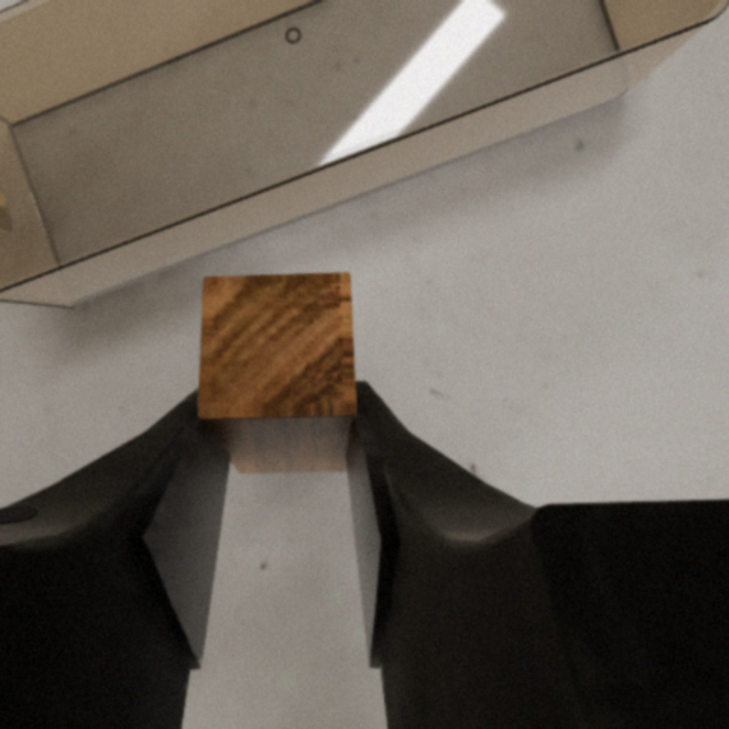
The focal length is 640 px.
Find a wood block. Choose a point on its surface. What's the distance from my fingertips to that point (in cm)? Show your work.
Where the fingertips would meet: at (284, 368), depth ~ 14.4 cm
Wood block: at (272, 336), depth ~ 12.1 cm
Forward = object depth - fingertip depth = 12.1 - 14.4 = -2.3 cm
Right of the fingertips ~ -0.2 cm
Down from the fingertips ~ -0.6 cm
Straight-line distance = sqrt(forward**2 + right**2 + down**2) = sqrt((-2.3)**2 + (-0.2)**2 + (-0.6)**2) = 2.4 cm
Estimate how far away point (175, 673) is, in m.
0.110
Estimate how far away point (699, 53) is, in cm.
22.6
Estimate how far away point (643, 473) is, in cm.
23.4
